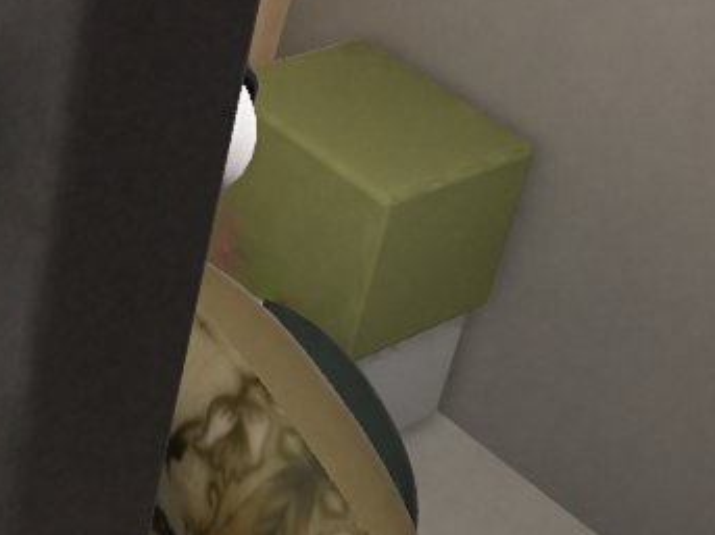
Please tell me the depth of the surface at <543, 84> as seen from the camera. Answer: 2.02 metres
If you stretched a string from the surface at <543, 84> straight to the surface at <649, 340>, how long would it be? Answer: 0.33 metres
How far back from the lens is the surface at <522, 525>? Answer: 2.14 metres
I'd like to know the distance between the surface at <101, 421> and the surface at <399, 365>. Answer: 1.34 metres
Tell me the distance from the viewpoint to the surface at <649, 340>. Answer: 2.01 metres
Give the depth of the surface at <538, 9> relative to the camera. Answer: 1.99 metres
